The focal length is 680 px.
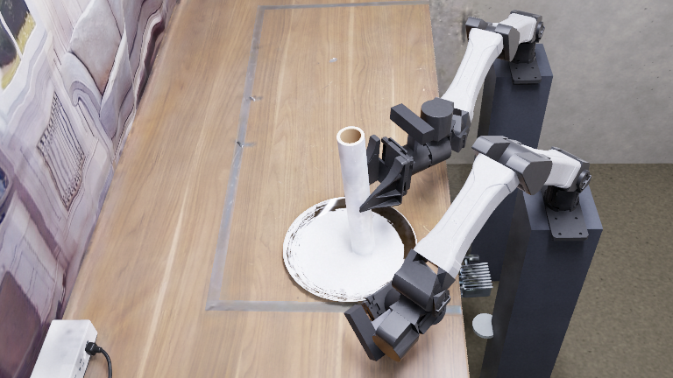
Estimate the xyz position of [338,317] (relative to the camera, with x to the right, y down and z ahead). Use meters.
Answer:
(0.004, 0.233, 1.238)

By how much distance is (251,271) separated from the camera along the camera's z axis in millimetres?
1319

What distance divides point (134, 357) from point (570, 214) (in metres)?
0.878

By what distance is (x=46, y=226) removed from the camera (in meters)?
1.213

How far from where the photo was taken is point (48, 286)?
1.226m

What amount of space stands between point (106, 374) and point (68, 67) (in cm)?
57.7

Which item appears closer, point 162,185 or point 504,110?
point 162,185

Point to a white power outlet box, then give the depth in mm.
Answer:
(72, 361), 1147 mm

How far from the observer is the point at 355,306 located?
1108mm

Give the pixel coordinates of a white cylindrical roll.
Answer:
(357, 148)

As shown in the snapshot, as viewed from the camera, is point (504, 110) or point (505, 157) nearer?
point (505, 157)

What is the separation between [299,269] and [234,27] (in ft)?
2.911

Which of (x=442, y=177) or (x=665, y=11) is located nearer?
(x=442, y=177)

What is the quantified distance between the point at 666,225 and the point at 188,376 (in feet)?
6.366

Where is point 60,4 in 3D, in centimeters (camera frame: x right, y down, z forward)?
(-51.1, -34.1, 125.8)

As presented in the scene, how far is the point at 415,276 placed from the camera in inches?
39.68

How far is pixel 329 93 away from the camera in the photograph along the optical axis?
169.0cm

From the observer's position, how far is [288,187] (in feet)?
4.827

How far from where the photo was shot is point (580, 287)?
1494 millimetres
